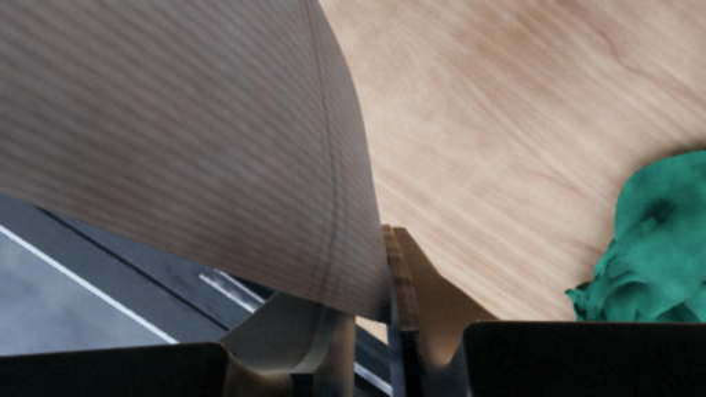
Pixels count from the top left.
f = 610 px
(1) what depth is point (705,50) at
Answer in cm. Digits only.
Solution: 23.8
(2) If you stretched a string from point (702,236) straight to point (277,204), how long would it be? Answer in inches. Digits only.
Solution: 10.0
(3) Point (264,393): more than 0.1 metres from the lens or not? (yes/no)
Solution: No
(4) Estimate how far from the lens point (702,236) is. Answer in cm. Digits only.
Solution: 26.7
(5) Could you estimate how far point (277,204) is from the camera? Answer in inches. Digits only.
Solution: 2.8
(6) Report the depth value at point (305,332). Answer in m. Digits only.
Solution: 0.085
